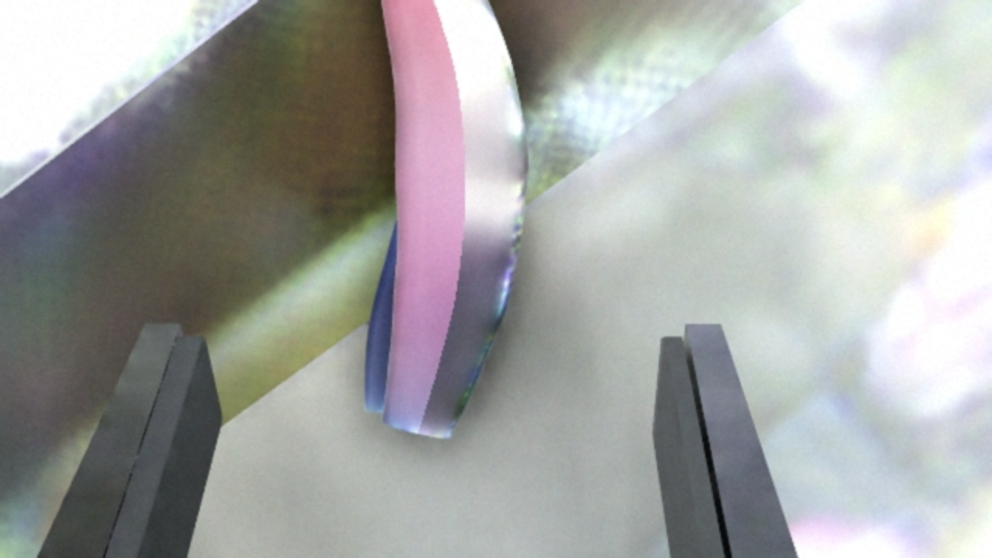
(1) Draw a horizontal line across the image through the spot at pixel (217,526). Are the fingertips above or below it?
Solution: In the image, the fingertips are above the spot at pixel (217,526).
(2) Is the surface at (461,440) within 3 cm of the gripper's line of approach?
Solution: no
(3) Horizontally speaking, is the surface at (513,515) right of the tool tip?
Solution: yes
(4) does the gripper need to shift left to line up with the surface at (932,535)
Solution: no
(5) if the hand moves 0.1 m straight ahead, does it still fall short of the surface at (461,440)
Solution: no
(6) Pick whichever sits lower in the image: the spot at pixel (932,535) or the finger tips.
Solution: In the image, the spot at pixel (932,535) appears lower than the finger tips.
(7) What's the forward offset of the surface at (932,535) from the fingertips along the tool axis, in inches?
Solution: In the gripper's forward direction, the gap from the tips to the surface at (932,535) measures 1.3 in.
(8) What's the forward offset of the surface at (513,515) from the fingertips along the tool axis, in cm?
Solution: The approach-axis offset between the TCP and the surface at (513,515) is 3.5 cm.
